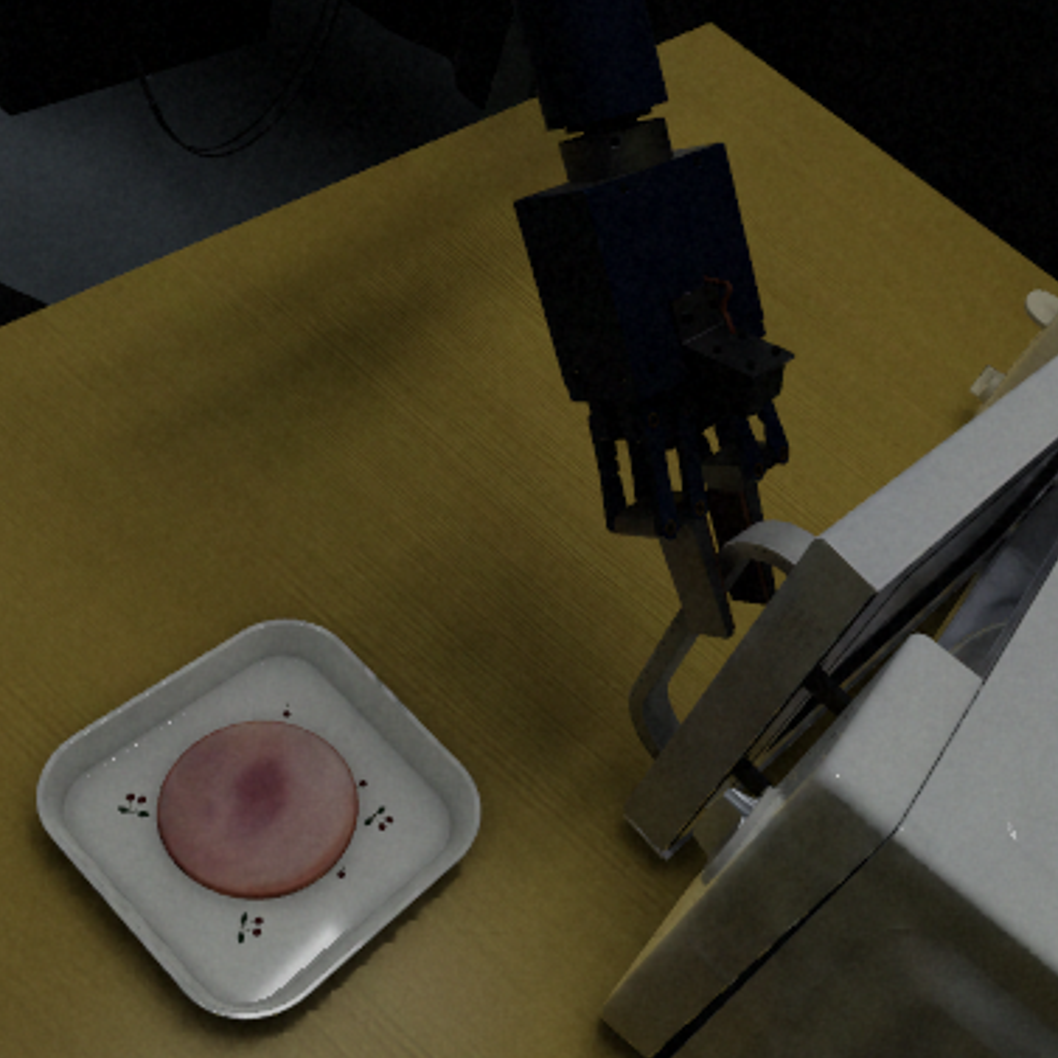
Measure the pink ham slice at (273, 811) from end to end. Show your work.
True span ≈ 8.5 cm
Endpoints: (157, 811), (359, 811)
Apparent span = 359 − 157 = 202 px
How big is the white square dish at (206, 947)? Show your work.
True span ≈ 14.9 cm
Endpoints: (125, 923), (386, 689)
Apparent span = √((386 − 125)² + (923 − 689)²) = 351 px
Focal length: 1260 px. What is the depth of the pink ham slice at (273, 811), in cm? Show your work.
Distance from the camera = focal length × true span ÷ apparent span = 1260 × 8.5 ÷ 202 = 53.0 cm
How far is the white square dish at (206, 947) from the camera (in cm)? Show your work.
Distance from the camera = focal length × true span ÷ apparent span = 1260 × 14.9 ÷ 351 = 53.5 cm
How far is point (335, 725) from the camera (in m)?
0.610
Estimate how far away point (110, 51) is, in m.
1.818
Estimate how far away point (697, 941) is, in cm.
48.3
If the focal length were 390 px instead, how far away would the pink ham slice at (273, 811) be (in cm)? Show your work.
Distance from the camera = focal length × true span ÷ apparent span = 390 × 8.5 ÷ 202 = 16.4 cm
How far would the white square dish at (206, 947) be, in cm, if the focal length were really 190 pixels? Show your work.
Distance from the camera = focal length × true span ÷ apparent span = 190 × 14.9 ÷ 351 = 8.1 cm
